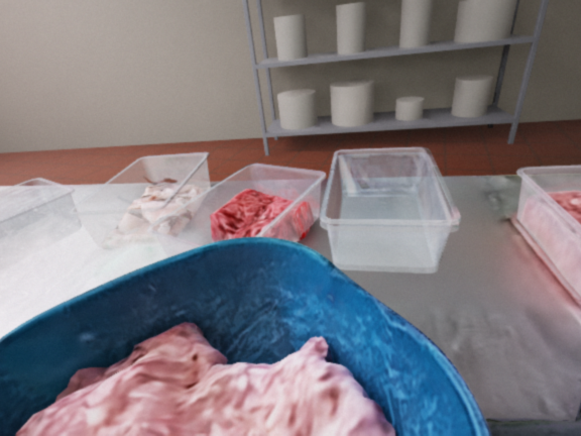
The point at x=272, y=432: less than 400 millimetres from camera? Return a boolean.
True
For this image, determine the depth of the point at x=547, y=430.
Approx. 188 millimetres.
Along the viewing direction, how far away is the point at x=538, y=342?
Approx. 249 millimetres.
